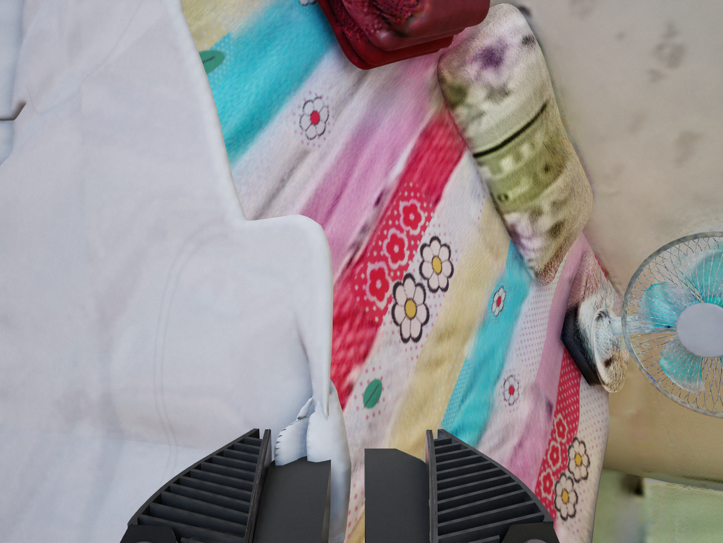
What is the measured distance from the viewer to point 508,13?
3.361 ft

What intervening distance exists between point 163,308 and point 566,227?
106.8 cm

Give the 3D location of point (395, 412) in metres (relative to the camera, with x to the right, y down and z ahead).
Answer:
(0.045, 0.190, 0.788)

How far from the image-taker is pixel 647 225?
50.35 inches

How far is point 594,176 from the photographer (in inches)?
48.70

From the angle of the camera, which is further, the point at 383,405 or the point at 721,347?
the point at 721,347

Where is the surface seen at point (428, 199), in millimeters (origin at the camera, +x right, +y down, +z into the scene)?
(106, -113, 922)

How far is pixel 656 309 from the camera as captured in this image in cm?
115.5

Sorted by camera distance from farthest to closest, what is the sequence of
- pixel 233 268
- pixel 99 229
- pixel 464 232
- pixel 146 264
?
pixel 464 232 → pixel 99 229 → pixel 146 264 → pixel 233 268

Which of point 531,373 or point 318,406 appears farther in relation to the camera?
point 531,373

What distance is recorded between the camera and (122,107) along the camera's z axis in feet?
0.766

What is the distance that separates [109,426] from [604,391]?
4.160ft

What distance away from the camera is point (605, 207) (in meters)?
1.285

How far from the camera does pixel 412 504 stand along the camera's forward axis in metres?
0.129

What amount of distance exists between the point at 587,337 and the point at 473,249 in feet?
1.385

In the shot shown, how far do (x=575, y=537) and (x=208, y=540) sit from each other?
1.174m

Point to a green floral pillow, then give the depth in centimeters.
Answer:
[505,97], 99.5 centimeters

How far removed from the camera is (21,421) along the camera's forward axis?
31.4 centimetres
